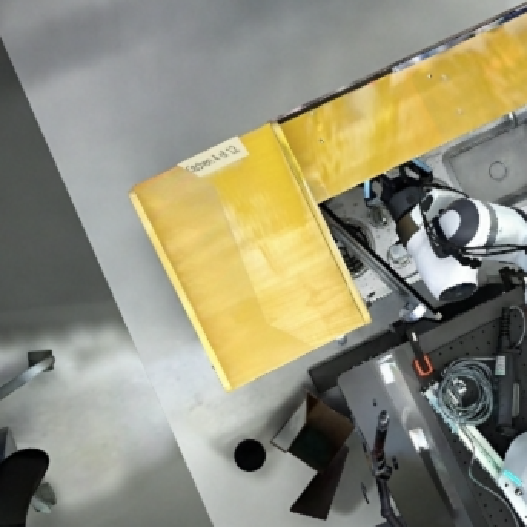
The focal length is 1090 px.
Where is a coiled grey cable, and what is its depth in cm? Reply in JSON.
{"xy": [444, 384], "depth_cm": 217.9}
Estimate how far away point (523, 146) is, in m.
2.465
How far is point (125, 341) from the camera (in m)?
2.836
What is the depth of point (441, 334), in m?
2.237
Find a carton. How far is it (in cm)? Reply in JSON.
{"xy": [314, 441], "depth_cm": 278.3}
